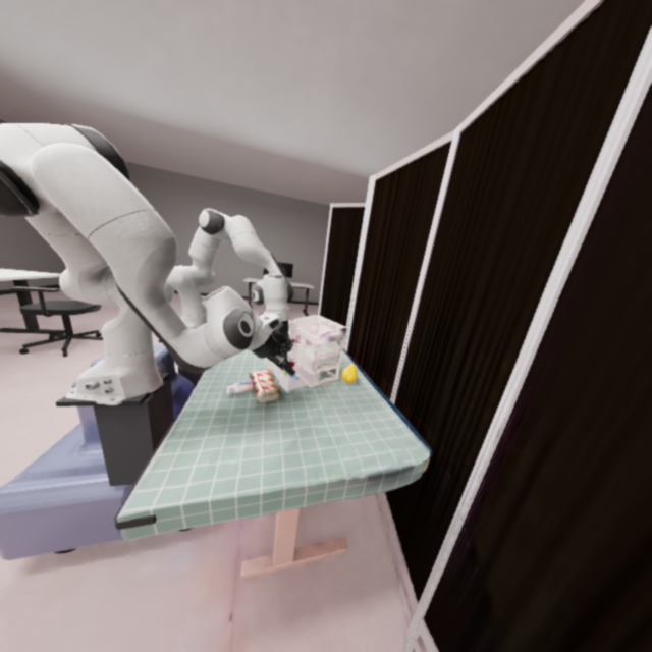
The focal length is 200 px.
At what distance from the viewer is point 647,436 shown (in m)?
0.28

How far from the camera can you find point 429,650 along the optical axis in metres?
0.59

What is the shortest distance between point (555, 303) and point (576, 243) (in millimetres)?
102

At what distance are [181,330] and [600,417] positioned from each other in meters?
0.78

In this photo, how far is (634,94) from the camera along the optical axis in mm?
304

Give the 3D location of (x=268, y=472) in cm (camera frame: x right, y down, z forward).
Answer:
(-13.3, 33.8, 47.3)

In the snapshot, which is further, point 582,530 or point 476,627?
point 476,627

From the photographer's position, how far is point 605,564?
31.4 centimetres

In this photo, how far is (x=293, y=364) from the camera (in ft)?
3.21

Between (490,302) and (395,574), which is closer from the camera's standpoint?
(490,302)

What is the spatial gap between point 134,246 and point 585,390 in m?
0.77

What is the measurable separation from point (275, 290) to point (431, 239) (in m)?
0.66

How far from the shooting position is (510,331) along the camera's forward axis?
0.47m

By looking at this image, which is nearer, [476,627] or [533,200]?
[533,200]

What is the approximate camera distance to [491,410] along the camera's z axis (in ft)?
1.64

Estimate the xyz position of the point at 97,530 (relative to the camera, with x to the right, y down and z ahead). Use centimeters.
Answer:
(-81.7, 72.9, 73.1)

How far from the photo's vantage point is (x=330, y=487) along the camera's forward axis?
0.48m
